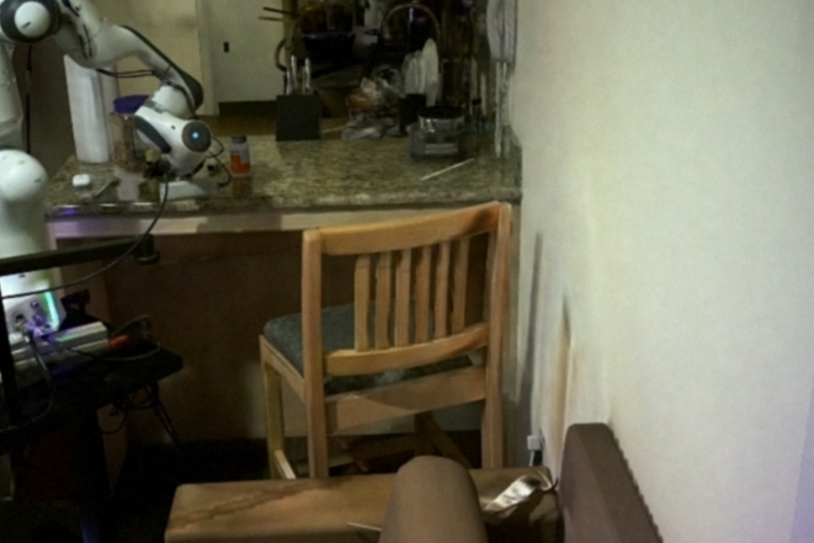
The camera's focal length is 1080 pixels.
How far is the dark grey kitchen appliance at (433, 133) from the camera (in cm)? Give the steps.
Real span ≈ 16.9 cm
Opposite edges: (409, 133), (472, 133)
Span in pixels = 472 - 409 = 63 px
Distance = focal length * real span / span in pixels = 1080 * 16.9 / 63 = 289.7 cm
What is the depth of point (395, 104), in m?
3.557
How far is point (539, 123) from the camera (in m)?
2.384
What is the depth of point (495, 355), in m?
2.516
